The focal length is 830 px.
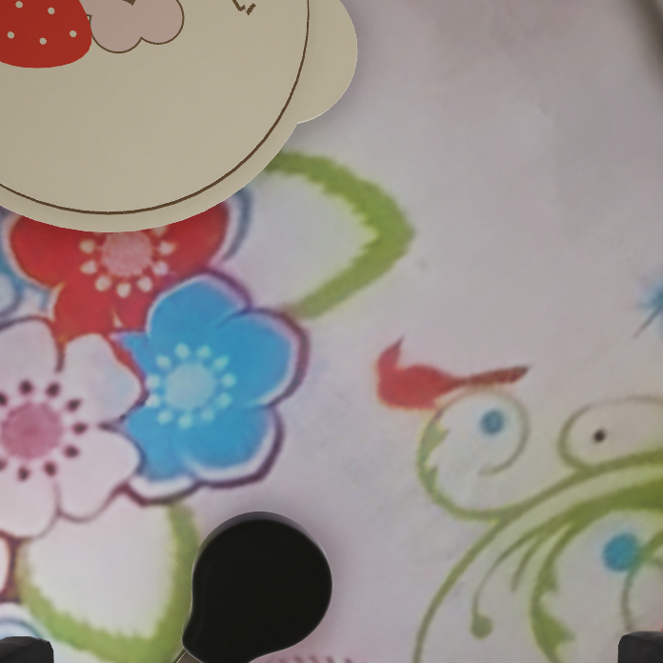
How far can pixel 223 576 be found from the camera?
0.161 m

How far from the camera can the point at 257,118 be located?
0.493 feet

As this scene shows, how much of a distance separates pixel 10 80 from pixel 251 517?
0.092 m

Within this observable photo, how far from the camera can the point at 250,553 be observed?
0.530 ft

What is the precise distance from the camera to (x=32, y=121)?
0.145 metres

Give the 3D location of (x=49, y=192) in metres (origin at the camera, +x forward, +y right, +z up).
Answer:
(0.147, -0.050, 0.024)

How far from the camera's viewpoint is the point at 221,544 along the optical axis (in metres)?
0.161

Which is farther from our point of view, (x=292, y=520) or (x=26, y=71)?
(x=292, y=520)

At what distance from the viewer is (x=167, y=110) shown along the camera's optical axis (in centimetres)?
14.8

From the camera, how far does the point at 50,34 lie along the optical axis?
0.469 ft

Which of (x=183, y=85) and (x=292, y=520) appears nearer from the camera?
(x=183, y=85)

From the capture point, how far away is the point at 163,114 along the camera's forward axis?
148 mm

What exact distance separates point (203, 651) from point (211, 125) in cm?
10.0

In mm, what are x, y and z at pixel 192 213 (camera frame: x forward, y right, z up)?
(154, -26, 22)

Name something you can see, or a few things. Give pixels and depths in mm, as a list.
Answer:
- black car key [261,601]: 163 mm
